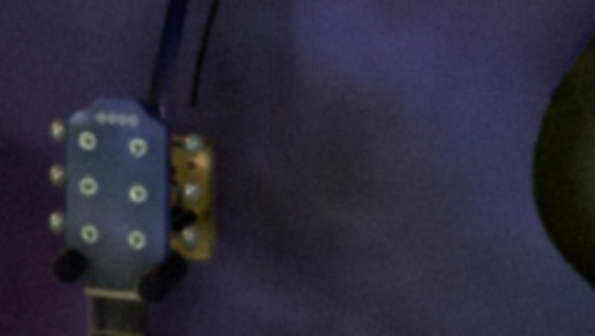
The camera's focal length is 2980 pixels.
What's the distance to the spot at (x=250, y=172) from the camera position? 7.6 ft
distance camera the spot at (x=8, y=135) 7.8 ft
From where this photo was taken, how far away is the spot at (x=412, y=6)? 7.3 ft
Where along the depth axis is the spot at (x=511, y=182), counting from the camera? 7.5 ft
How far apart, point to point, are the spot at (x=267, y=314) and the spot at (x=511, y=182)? 0.8 ft
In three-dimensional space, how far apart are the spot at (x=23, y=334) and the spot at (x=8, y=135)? 0.6 ft
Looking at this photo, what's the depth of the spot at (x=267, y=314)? 7.8 ft
